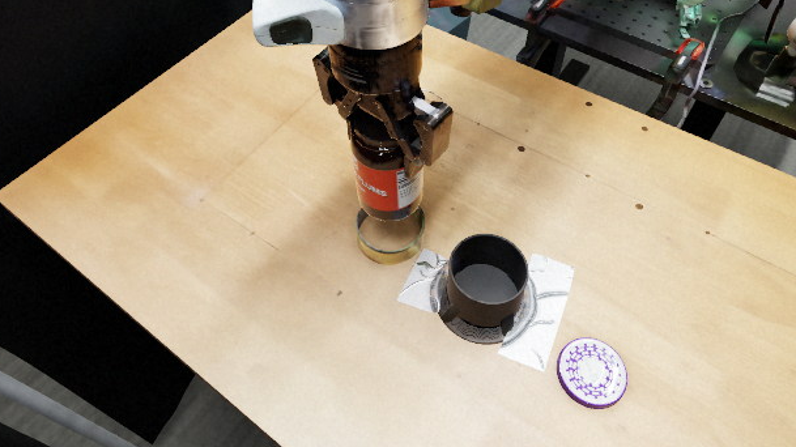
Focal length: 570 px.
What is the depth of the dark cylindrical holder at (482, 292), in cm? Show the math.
Actual span ≈ 11.2 cm
Opposite edges: (473, 342), (496, 235)
Apparent span = √((496 - 473)² + (342 - 235)²) = 109 px
Depth = focal length · actual span / apparent span = 570 · 11.2 / 109 = 58.6 cm
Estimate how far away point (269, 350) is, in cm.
58.6
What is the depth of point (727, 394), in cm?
54.6
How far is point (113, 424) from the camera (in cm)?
135.2
